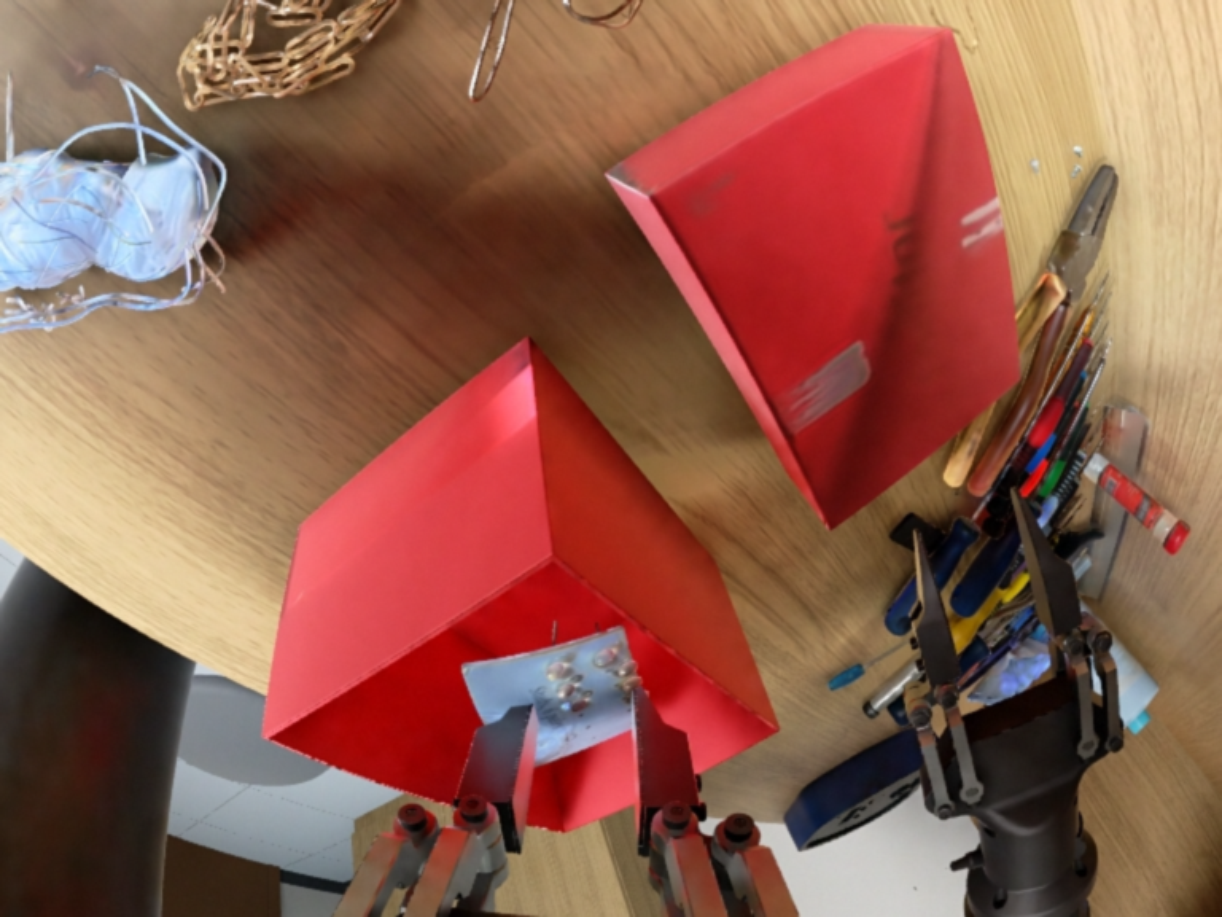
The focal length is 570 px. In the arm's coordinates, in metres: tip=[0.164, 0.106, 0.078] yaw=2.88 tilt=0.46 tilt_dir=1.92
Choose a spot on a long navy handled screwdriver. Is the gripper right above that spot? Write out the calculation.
Long navy handled screwdriver: at (945, 554)
Going straight down, the gripper lands at: (554, 579)
Error right in the image ≈ 0.207 m
Error up in the image ≈ -0.041 m (measured in the arm's xy plane; from this camera angle, the point appears above the landing spot)
Image right, in the arm's axes = (cos(yaw), sin(yaw)) = (cos(2.88), sin(2.88)) = (-0.966, 0.259)
Image up, in the arm's axes = (-sin(yaw), cos(yaw)) = (-0.259, -0.966)
Move = error right × image right + error up × image up = 0.207 × (-0.966, 0.259) + (-0.041) × (-0.259, -0.966) = (-0.189, 0.093) m
New position = tip + move = (0.164, 0.106) + (-0.189, 0.093) = (-0.025, 0.199) m
Length of the move = √((-0.189)² + 0.093²) = 0.211 m
Lined up (within 0.02 m)? 0.211 ≥ 0.02, so no
